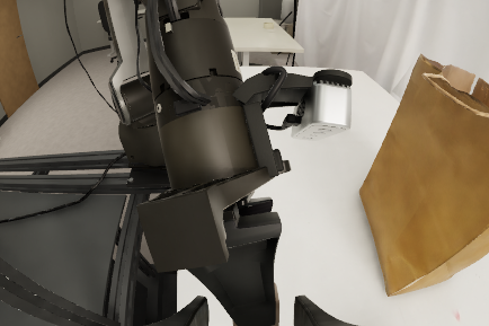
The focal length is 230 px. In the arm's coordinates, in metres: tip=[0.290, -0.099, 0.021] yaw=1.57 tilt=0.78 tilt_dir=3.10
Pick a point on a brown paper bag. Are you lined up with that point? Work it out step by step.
Brown paper bag: at (437, 199)
Where the gripper would land if it went straight down: (251, 315)
Offset right in the picture ≈ 0.205 m
Offset up in the picture ≈ 0.083 m
Picture right, in the arm's axes = (cos(yaw), sin(yaw)) = (cos(1.57), sin(1.57)) = (0.001, 1.000)
Picture up, in the arm's axes = (-sin(yaw), cos(yaw)) = (-1.000, 0.001)
Move = offset right × picture right + offset up × picture up = 0.205 × (0.001, 1.000) + 0.083 × (-1.000, 0.001) = (-0.083, 0.205) m
Target = tip + move = (0.290, -0.099) + (-0.083, 0.205) = (0.207, 0.106) m
Distance to move = √((-0.083)² + 0.205²) = 0.221 m
Lined up (within 0.02 m)? 0.221 ≥ 0.02, so no
